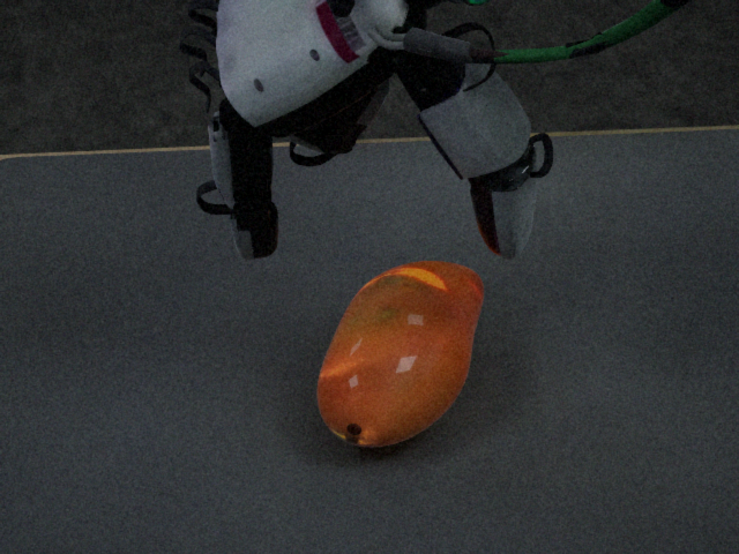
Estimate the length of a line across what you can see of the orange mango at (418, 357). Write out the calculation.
Actual span ≈ 6.5 cm
Edge pixels: (336, 331), (467, 374)
Apparent span = √((467 - 336)² + (374 - 331)²) = 138 px
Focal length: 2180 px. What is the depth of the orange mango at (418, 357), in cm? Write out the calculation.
Distance from the camera = focal length · actual span / apparent span = 2180 · 6.5 / 138 = 102.7 cm
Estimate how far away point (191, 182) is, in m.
1.196
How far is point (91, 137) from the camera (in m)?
2.562
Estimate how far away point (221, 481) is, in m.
1.014
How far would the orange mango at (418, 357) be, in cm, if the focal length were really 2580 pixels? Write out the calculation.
Distance from the camera = focal length · actual span / apparent span = 2580 · 6.5 / 138 = 121.5 cm
